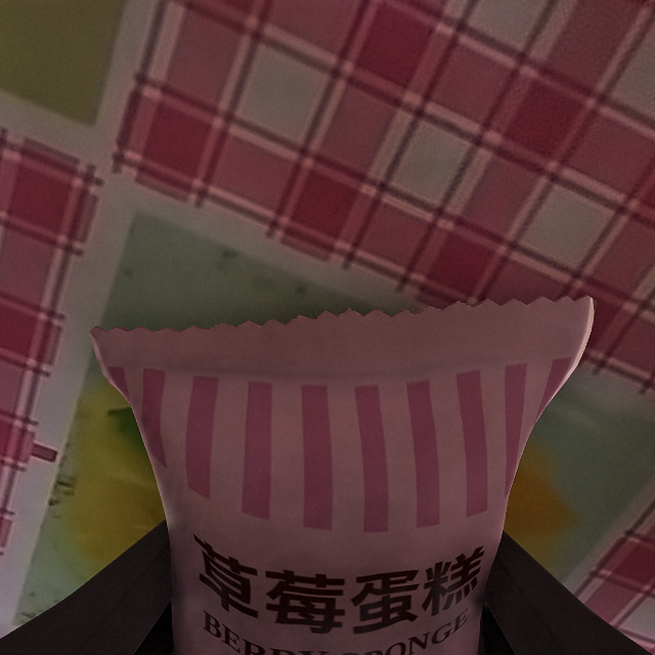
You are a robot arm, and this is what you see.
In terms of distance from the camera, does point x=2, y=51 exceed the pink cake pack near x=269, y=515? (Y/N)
Y.
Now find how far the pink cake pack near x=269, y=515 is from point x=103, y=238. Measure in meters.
0.060 m.
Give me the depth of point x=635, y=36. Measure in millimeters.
90 mm.
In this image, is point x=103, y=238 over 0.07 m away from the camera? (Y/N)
Y.
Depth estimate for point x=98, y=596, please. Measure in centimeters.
7.4 cm.
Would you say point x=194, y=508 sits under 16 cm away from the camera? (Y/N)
Y.
